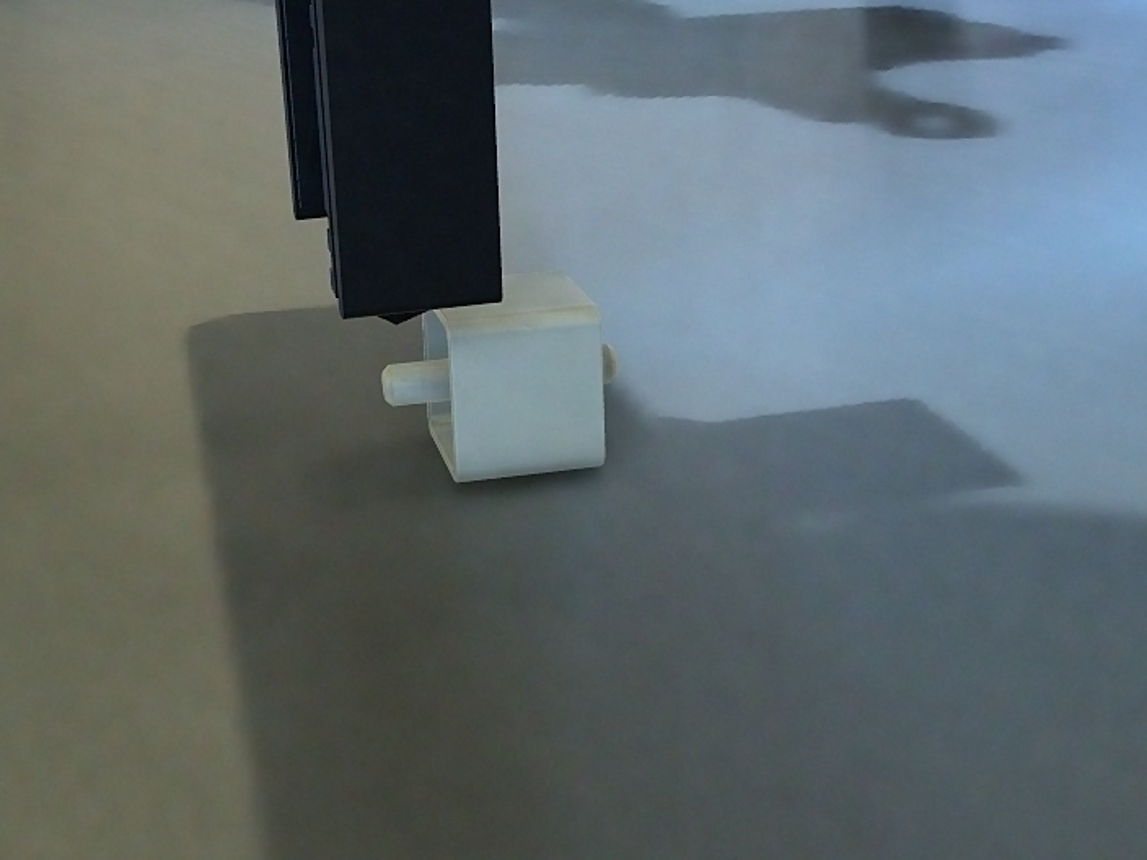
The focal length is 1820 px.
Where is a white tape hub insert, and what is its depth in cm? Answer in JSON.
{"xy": [546, 399], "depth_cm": 19.4}
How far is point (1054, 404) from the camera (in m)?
0.211
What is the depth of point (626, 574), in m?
0.172
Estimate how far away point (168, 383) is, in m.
0.236
